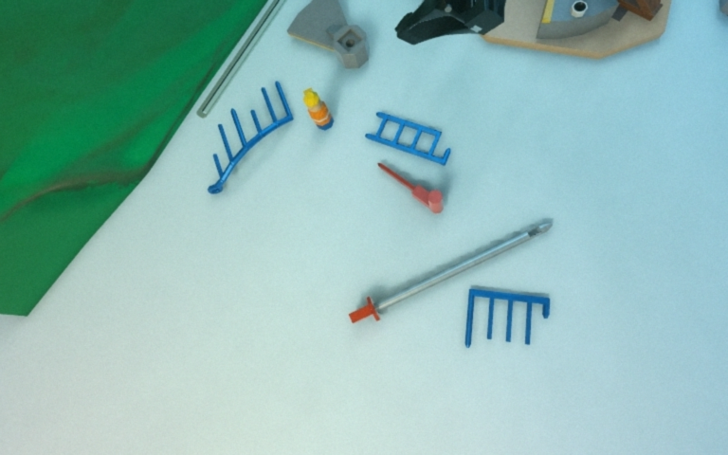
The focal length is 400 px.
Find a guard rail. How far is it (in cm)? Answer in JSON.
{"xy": [424, 154], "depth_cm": 44.1}
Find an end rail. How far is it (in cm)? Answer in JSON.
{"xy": [510, 301], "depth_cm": 39.6}
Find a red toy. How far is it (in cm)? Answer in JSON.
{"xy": [426, 196], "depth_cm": 42.3}
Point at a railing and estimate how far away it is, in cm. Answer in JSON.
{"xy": [231, 163], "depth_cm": 45.3}
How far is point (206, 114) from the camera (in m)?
0.509
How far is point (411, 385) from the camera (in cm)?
40.3
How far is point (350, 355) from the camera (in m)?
0.419
